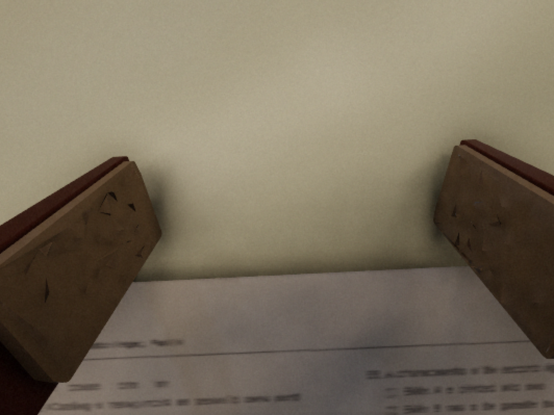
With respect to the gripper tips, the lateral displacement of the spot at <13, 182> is 7.8 cm left.
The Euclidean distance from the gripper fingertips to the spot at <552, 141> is 7.2 cm.
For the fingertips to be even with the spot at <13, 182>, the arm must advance 0.7 cm.
